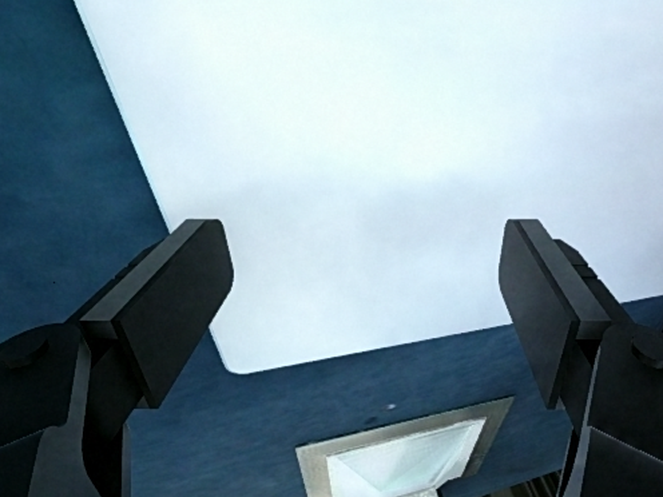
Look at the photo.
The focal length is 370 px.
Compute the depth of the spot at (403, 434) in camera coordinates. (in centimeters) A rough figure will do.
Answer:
35 centimeters
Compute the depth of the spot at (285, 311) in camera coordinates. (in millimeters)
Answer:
188 millimeters
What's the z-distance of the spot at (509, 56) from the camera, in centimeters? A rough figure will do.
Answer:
11 centimeters
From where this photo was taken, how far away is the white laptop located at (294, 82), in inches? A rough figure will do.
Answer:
4 inches
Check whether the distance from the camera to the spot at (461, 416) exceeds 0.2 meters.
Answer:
yep
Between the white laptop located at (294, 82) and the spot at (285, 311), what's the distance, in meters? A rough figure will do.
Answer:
0.11 meters
